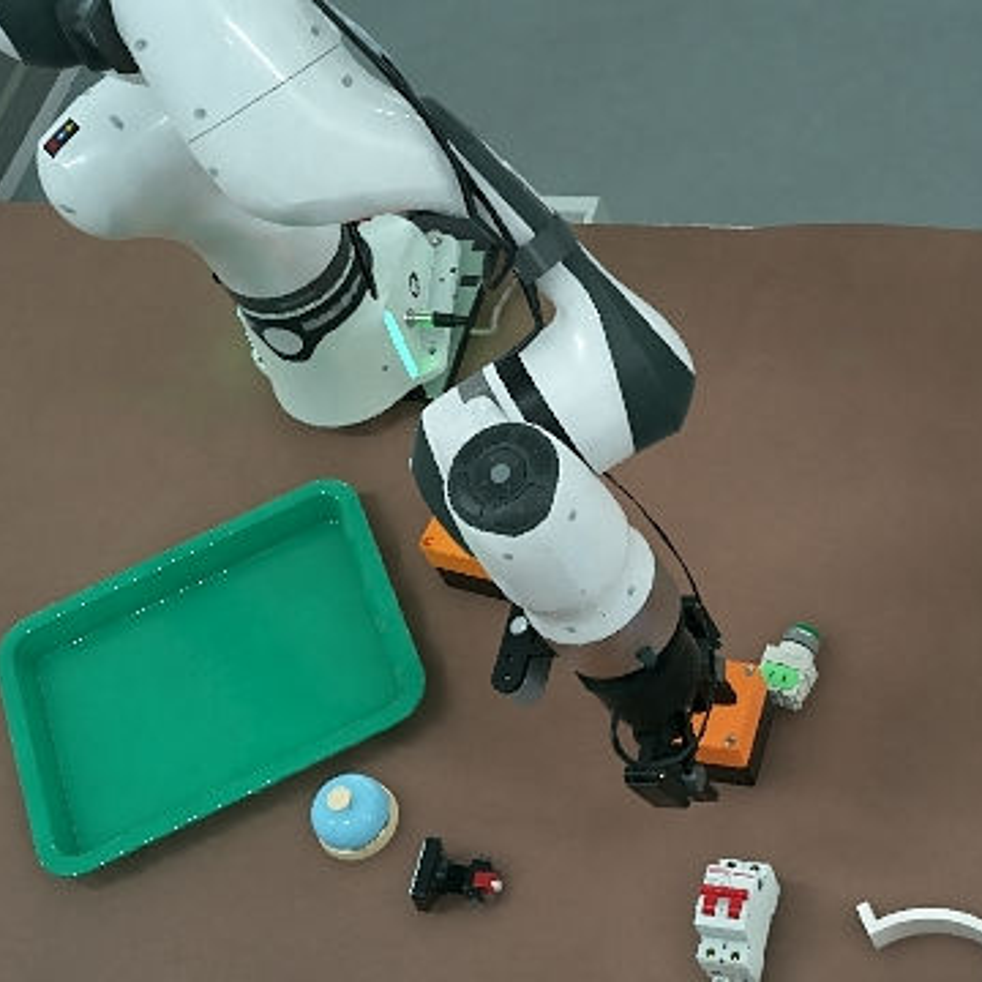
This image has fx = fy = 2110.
The estimated width of the green tray is 1.1 ft.
The white circuit breaker sits 4.8 ft from the camera.
The black switch near [437, 866] sits 5.2 ft from the camera.
